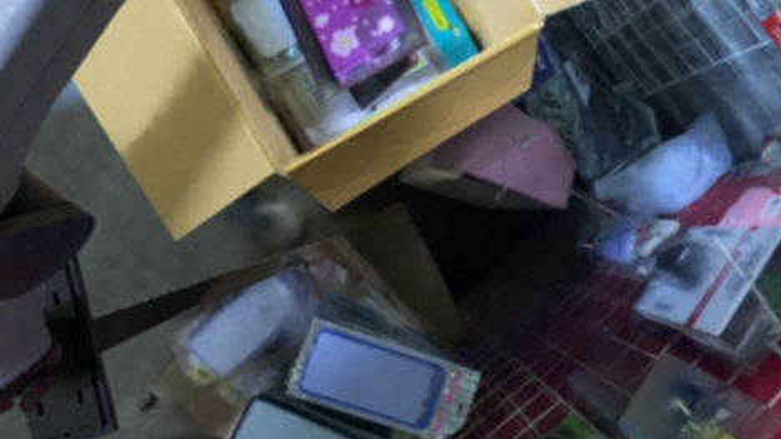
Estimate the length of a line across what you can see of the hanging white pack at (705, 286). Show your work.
Real span ≈ 12.7 cm
Edges: (679, 329), (744, 225)
Apparent span = √((744 − 679)² + (329 − 225)²) = 123 px
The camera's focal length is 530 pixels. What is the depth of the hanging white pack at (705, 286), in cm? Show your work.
Distance from the camera = focal length × real span ÷ apparent span = 530 × 12.7 ÷ 123 = 54.7 cm
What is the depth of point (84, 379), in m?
0.579
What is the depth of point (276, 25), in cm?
54.3
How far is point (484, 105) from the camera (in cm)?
49.7
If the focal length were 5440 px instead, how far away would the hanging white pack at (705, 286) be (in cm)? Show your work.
Distance from the camera = focal length × real span ÷ apparent span = 5440 × 12.7 ÷ 123 = 561.7 cm
